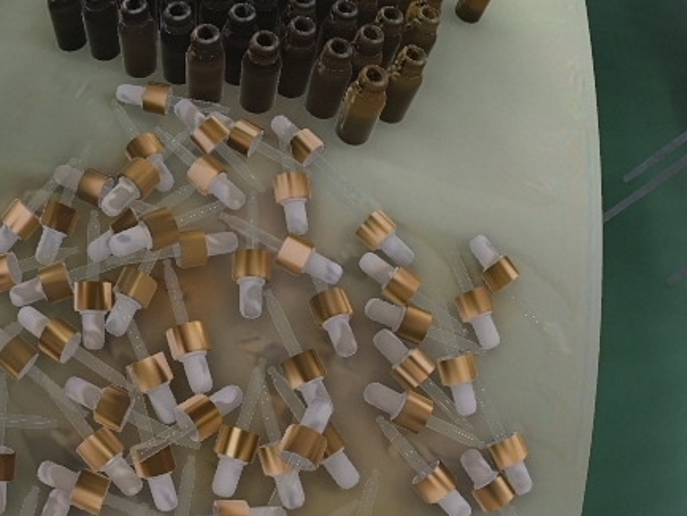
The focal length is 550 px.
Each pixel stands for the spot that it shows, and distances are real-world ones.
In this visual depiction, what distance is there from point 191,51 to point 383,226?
0.150 meters

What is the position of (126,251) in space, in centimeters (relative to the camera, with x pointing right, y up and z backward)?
(-10.7, 0.2, -25.6)

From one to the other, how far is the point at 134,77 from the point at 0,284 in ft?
0.524

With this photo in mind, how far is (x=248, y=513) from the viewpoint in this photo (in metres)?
0.235

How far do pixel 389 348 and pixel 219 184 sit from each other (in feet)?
0.420

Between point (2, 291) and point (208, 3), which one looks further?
point (208, 3)

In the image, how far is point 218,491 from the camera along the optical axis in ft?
0.788

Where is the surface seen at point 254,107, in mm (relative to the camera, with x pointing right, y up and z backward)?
(-55, 93, -329)

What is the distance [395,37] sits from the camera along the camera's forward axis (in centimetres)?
33.1

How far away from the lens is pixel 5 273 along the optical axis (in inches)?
9.75

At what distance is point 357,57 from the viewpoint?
0.318 metres

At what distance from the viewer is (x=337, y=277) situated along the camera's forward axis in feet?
0.947

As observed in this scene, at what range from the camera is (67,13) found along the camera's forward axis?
293 millimetres

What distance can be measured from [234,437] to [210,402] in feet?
0.065

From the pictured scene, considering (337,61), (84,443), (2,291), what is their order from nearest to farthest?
1. (84,443)
2. (2,291)
3. (337,61)

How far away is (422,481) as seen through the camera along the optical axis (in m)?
0.259

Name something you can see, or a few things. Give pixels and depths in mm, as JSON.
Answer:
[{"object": "gold dropper", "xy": [116, 402], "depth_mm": 240}, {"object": "amber bottle", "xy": [357, 132], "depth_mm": 329}]

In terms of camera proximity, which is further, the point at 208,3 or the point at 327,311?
the point at 208,3
